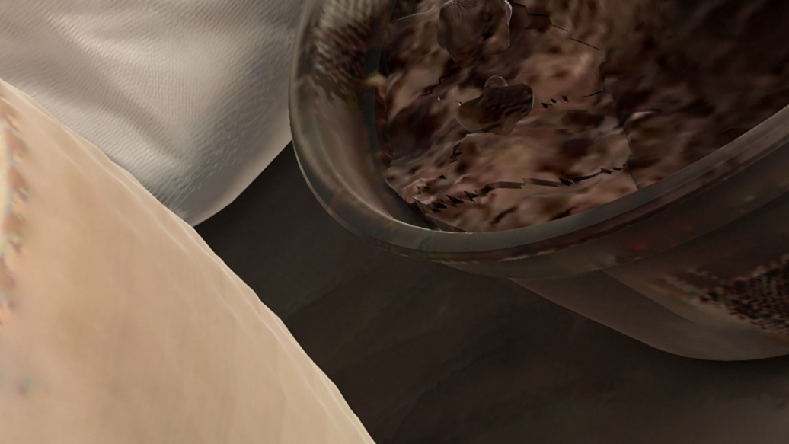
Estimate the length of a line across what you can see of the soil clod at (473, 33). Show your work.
True size ≈ 1.3 cm
Endpoints: (436, 33), (509, 33)
Size in pixels = 509 - 436 = 73 px
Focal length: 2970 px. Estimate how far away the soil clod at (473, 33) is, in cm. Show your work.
Distance from the camera = focal length · true size / size in pixels = 2970 · 1.3 / 73 = 52.9 cm
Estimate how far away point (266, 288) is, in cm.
57.9
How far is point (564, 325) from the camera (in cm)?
50.8
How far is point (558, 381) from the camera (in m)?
0.499
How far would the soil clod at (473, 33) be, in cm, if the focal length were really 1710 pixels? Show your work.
Distance from the camera = focal length · true size / size in pixels = 1710 · 1.3 / 73 = 30.5 cm
